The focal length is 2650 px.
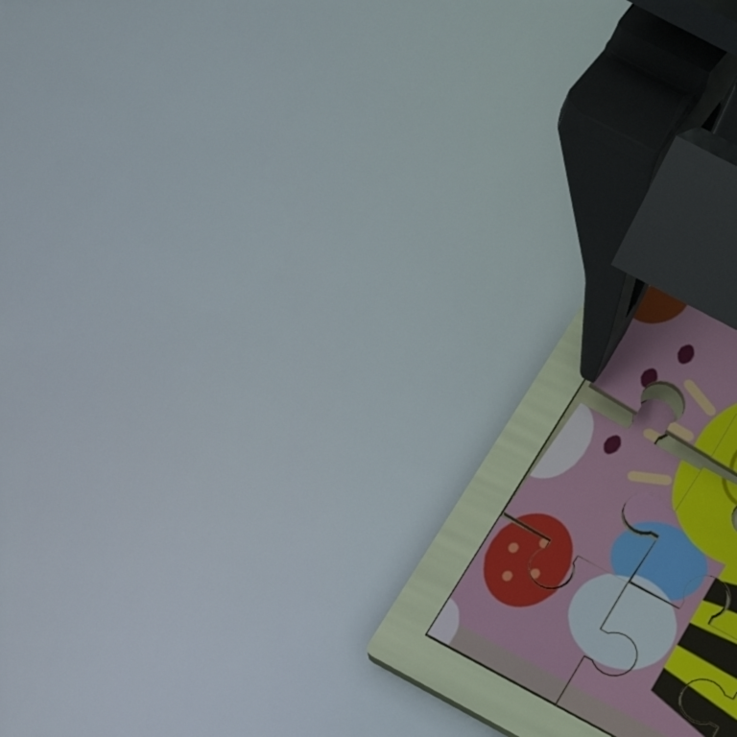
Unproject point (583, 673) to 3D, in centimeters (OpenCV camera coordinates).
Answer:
(4.2, 6.0, 52.2)

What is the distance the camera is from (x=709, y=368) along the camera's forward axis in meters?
0.55

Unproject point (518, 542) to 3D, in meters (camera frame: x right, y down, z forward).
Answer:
(0.030, 0.035, 0.536)

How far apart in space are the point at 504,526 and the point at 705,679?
0.169ft

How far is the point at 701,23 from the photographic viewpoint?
45.8 centimetres

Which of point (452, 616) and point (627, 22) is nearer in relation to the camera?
point (627, 22)

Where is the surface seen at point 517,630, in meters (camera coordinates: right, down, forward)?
(0.030, 0.052, 0.527)

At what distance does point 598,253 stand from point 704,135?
0.292ft

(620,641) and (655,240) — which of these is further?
(620,641)

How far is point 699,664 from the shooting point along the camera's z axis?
1.710ft

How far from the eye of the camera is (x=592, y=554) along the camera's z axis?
53.4 centimetres

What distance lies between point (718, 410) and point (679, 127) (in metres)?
0.08

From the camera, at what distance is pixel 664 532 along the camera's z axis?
0.54 metres

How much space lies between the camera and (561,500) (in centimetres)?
54.0

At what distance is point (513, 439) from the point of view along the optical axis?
548 millimetres

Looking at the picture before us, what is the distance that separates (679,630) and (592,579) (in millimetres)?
20

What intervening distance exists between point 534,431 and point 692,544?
41 millimetres

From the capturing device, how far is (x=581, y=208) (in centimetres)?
49.3

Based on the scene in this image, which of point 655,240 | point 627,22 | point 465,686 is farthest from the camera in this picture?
point 465,686

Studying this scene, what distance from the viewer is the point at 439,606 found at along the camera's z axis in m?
0.53

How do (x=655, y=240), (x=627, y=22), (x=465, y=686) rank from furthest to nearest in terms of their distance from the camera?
1. (x=465, y=686)
2. (x=627, y=22)
3. (x=655, y=240)

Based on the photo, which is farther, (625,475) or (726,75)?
(625,475)
